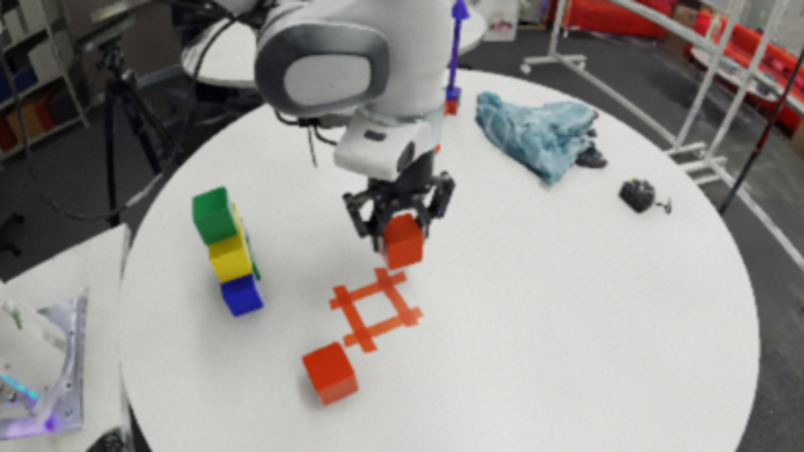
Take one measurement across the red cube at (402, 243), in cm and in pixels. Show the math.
True span ≈ 7.2 cm
Opposite edges: (401, 267), (405, 213)
Span in pixels = √((405 − 401)² + (267 − 213)²) = 54 px
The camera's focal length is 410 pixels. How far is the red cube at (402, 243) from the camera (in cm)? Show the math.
Depth = focal length × true span ÷ span in pixels = 410 × 7.2 ÷ 54 = 54.7 cm
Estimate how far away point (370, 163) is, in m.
0.349
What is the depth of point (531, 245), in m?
0.651
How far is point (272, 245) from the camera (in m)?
0.625
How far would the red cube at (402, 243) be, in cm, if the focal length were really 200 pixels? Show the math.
Depth = focal length × true span ÷ span in pixels = 200 × 7.2 ÷ 54 = 26.7 cm
